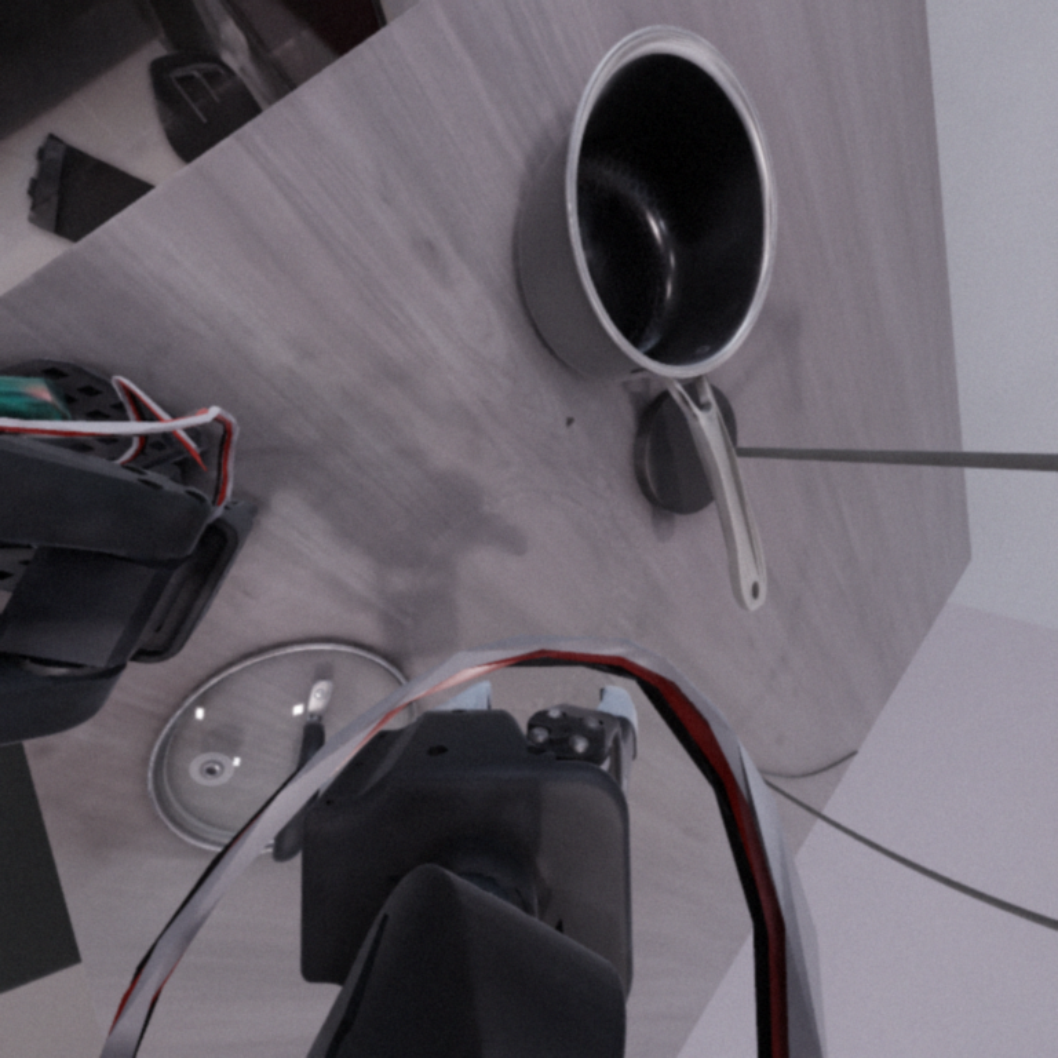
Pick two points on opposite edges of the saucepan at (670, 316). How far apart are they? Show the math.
Actual size ≈ 14.6 cm
Endpoints: (531, 312), (756, 319)
Size in pixels = √((756 − 531)² + (319 − 312)²) = 225 px
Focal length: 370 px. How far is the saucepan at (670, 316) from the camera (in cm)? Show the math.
Depth = focal length × actual size / size in pixels = 370 × 14.6 / 225 = 24.0 cm
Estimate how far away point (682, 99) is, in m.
0.21
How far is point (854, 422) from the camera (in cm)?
47.9
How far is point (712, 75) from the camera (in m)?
0.19
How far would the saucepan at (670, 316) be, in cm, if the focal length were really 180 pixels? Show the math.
Depth = focal length × actual size / size in pixels = 180 × 14.6 / 225 = 11.7 cm
